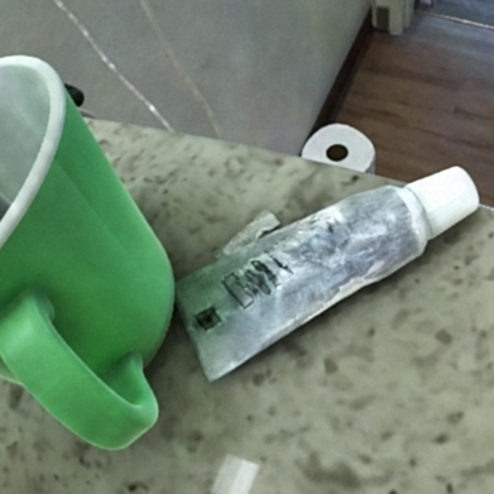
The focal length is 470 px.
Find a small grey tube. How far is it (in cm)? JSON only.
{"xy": [283, 289], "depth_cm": 14.1}
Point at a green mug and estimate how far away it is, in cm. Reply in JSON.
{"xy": [19, 296], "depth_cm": 8.2}
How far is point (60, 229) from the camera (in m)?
0.09
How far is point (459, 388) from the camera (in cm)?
13.1
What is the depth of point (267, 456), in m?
0.13
